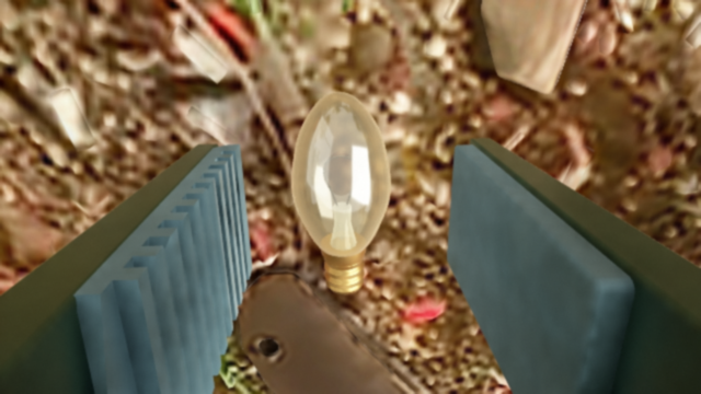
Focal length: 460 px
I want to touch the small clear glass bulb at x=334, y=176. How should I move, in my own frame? Move 0.2 cm to the left, 0.4 cm up and 0.5 cm forward.
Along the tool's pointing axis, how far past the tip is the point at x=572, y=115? The point at x=572, y=115 is 2.5 cm ahead.
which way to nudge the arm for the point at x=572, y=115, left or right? Right, I think.
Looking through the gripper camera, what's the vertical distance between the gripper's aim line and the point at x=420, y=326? Just 4.5 cm down.
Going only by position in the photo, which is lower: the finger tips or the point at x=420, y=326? In the photo, the point at x=420, y=326 appears lower than the finger tips.
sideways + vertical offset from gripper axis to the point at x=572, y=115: Aligning the claw with the point at x=572, y=115 in the end effector's frame takes 5.2 cm to the right and 1.2 cm up.
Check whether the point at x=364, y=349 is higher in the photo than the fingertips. No.
